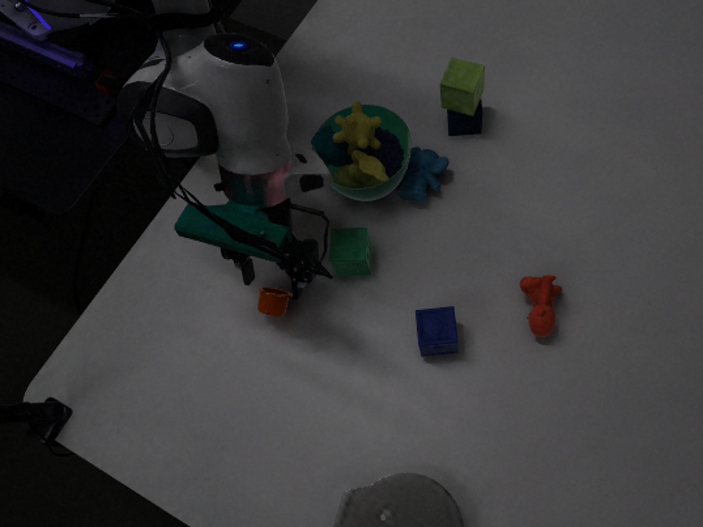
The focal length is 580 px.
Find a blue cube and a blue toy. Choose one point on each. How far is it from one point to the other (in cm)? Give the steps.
Blue cube: pixel (434, 326), depth: about 79.1 cm
Blue toy: pixel (418, 182), depth: about 88.8 cm
Gap across the image: about 22.1 cm
Depth gap = 88.8 - 79.1 = 9.7 cm
Straight-line distance = sqrt(gap across the image^2 + depth gap^2) = sqrt(22.1^2 + 9.7^2) = 24.1 cm
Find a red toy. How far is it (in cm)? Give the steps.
Location: (544, 319)
Edges: (540, 277), (544, 337)
Size in the image = sqrt((544 - 540)^2 + (337 - 277)^2) = 60 px
Actual size: about 8.4 cm
Distance = focal length * actual size / size in the image = 580 * 8.4 / 60 = 81.2 cm
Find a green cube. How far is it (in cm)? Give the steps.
Location: (348, 245)
Edges: (350, 227), (350, 275)
Size in the image = 275 - 227 = 48 px
Actual size: about 7.4 cm
Distance = focal length * actual size / size in the image = 580 * 7.4 / 48 = 89.4 cm
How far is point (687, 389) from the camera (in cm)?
79.1
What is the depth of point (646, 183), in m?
0.903
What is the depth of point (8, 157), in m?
0.878
